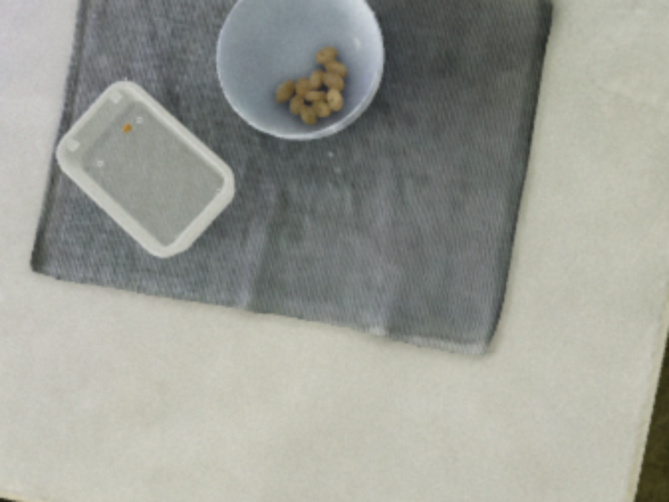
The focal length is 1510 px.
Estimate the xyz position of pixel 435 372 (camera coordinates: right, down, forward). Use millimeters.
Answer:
(91, 109, 1352)

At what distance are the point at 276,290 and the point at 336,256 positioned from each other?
0.063 meters

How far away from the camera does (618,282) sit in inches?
52.32

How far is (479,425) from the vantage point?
133.7cm

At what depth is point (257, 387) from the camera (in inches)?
54.55

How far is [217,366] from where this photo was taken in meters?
1.397

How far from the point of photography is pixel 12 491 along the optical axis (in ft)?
4.663

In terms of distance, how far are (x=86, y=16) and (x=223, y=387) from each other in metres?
0.382

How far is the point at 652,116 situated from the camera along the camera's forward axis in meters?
1.345

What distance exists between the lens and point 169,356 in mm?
1408

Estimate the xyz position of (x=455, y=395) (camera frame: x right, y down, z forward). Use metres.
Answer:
(0.108, 0.129, 1.345)

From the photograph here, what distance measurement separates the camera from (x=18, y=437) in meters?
1.428

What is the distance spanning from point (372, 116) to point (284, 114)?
0.080m
